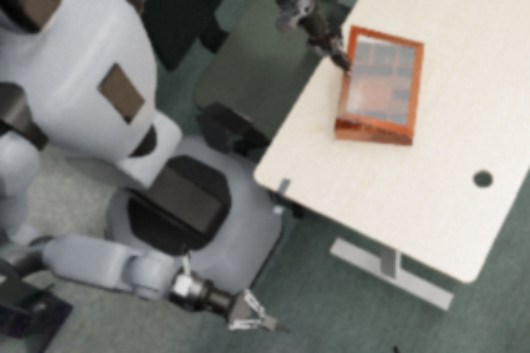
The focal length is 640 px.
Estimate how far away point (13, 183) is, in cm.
113.2
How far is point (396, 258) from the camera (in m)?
1.908
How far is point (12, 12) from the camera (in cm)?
94.7
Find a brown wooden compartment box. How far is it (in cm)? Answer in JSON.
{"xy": [385, 118], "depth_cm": 154.5}
